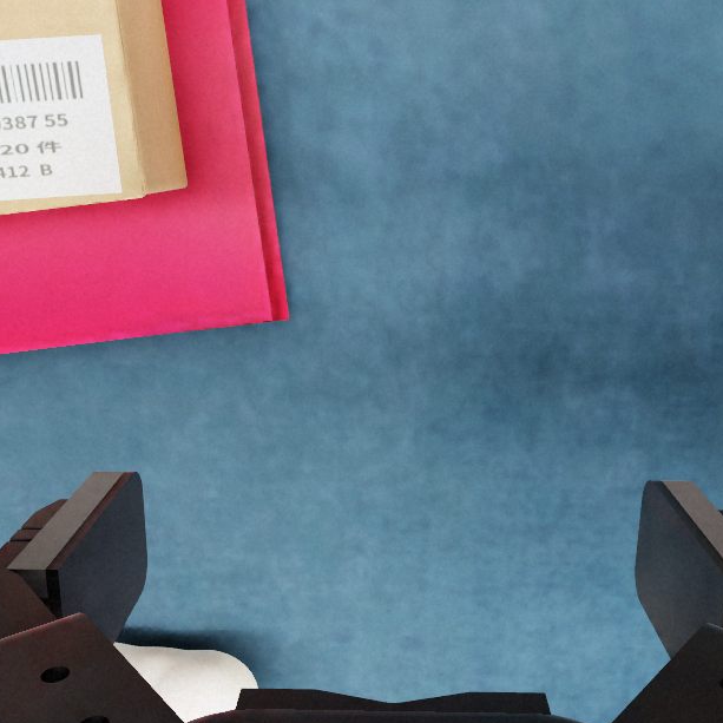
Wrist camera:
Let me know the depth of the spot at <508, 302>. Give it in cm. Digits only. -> 32.7
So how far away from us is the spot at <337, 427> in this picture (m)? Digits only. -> 0.341
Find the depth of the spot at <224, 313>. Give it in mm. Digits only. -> 321
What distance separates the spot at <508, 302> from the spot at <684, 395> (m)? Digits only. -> 0.079
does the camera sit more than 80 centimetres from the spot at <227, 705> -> no
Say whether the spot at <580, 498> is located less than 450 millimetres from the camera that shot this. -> yes
